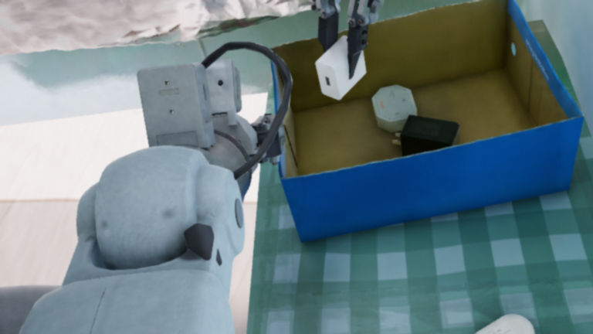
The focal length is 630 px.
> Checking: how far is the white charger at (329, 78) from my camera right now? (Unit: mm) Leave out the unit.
675
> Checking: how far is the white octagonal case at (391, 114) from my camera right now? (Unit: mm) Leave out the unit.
817
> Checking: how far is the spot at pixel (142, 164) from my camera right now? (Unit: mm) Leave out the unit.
372
